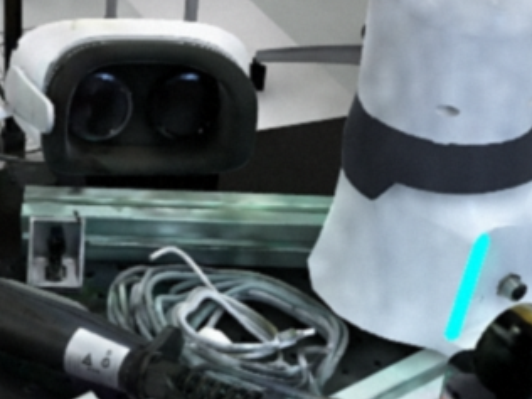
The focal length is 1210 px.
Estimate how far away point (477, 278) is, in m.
0.738
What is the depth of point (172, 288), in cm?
83.6
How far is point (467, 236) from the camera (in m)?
0.720
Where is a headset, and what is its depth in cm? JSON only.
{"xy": [103, 127], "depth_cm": 88.9}
